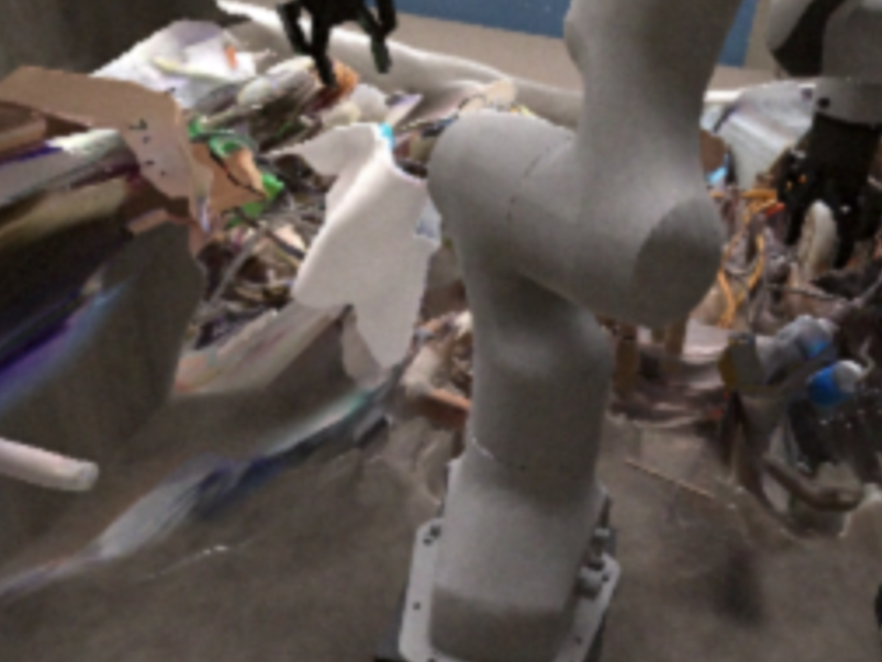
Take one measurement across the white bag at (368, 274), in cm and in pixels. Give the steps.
True span: about 26.3 cm
Edges: (339, 126), (387, 366)
Span in the image = sqrt((387 - 339)^2 + (366 - 126)^2) = 245 px
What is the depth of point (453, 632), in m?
0.65
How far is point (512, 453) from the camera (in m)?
0.66
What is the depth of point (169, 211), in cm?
90.4
